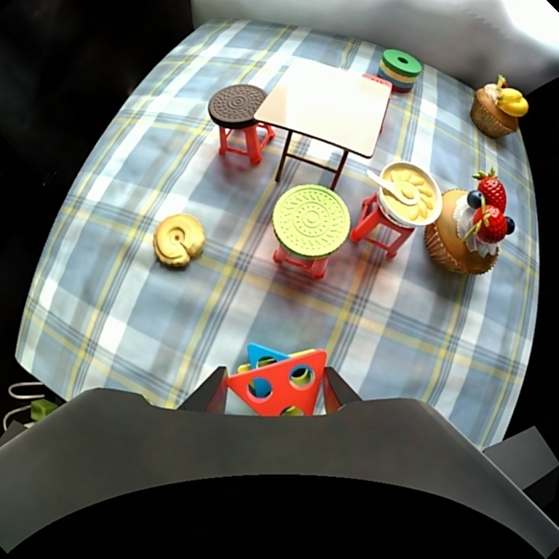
Compute the lateral displacement of the light green disc at [317, 220] from the center of the fingertips.
1) right by 25 millimeters
2) left by 25 millimeters
=> 1) right by 25 millimeters
Which way to the strawberry cupcake at [480, 218] from the tool tip, left or right?
1) right
2) left
=> 1) right
Break down the path from the hand to the small table at [346, 110] into its three gripper-frame parts.
1) left by 43 millimeters, then down by 135 millimeters, then forward by 62 millimeters
2) right by 43 millimeters, then up by 135 millimeters, then forward by 62 millimeters
3) right by 43 millimeters, then down by 135 millimeters, then forward by 62 millimeters
4) left by 43 millimeters, then up by 135 millimeters, then forward by 62 millimeters
=> 2) right by 43 millimeters, then up by 135 millimeters, then forward by 62 millimeters
The blue triangle at [255, 350], left or right of the fingertips, and how much?
=> Left by 11 millimeters.
Give me the side offset to the cupcake at [488, 112], measured from the fingertips.
1) right by 231 millimeters
2) left by 231 millimeters
=> 1) right by 231 millimeters
